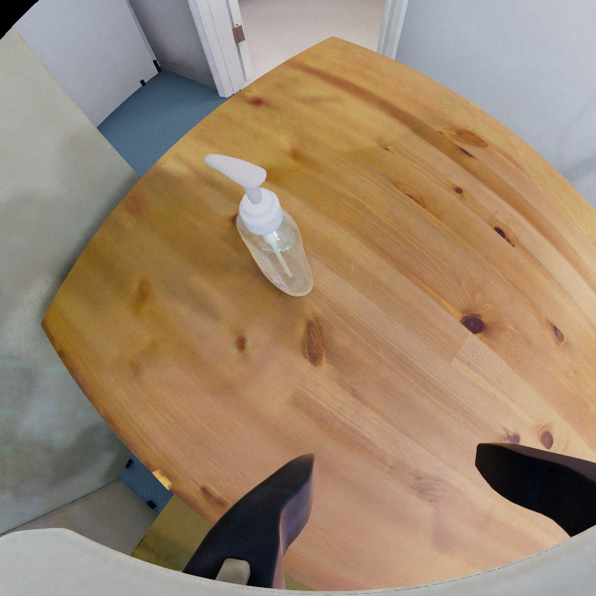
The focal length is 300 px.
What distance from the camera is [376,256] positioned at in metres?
0.328

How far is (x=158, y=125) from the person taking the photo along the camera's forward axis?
1.370m

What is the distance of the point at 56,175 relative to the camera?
28.2cm

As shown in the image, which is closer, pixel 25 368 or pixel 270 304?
pixel 270 304

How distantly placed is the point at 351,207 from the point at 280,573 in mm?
349

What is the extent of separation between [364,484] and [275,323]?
204mm

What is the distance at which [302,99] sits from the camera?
39.4 centimetres

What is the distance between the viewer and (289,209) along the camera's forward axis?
349 millimetres

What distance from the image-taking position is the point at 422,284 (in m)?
0.316

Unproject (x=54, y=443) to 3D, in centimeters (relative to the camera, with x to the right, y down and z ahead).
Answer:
(-62.5, 34.0, 50.9)

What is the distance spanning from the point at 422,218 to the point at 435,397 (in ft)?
0.701

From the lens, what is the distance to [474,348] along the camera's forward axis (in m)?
0.295

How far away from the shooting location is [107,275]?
0.354m

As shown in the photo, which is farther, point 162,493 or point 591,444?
point 162,493

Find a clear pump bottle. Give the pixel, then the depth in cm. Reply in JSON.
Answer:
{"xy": [275, 255], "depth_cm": 21.3}

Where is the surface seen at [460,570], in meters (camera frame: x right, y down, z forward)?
(0.204, 0.358, 0.228)

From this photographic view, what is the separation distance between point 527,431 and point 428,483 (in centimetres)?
14.7

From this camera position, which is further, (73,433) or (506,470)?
(73,433)
